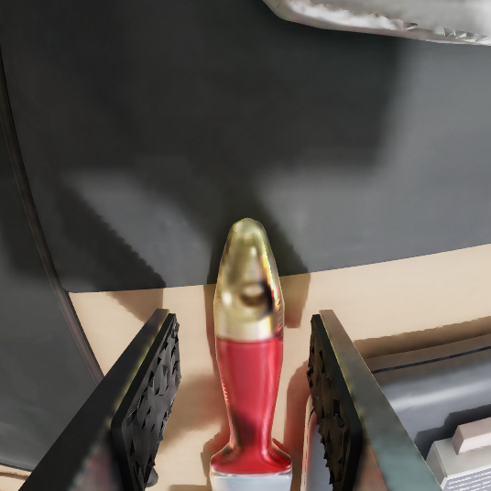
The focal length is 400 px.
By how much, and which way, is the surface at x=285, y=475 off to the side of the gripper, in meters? right 0.016 meters
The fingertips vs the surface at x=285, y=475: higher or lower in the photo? higher
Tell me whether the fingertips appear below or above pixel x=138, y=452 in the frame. above
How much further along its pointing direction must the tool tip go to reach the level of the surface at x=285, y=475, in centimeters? about 2.7 centimeters
